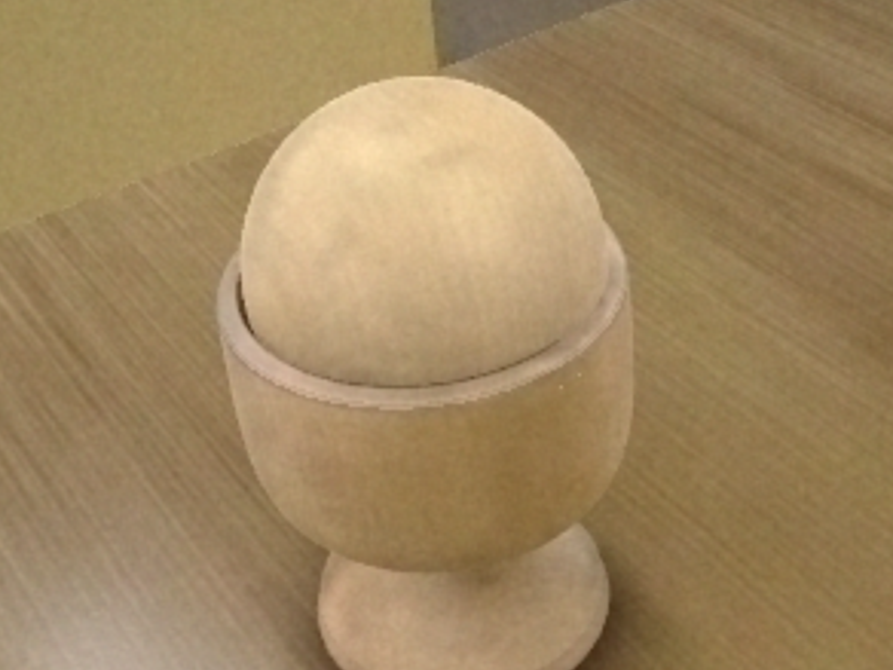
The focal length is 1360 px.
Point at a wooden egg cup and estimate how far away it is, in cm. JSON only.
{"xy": [432, 625], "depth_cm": 18.0}
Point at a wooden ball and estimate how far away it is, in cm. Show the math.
Location: (344, 282)
Opposite edges: (242, 230), (604, 230)
Size in the image = 604 - 242 = 362 px
True size: about 3.9 cm
Depth = focal length * true size / size in the image = 1360 * 3.9 / 362 = 14.7 cm
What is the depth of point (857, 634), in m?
0.188
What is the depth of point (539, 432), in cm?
14.7
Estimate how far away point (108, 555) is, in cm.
20.8
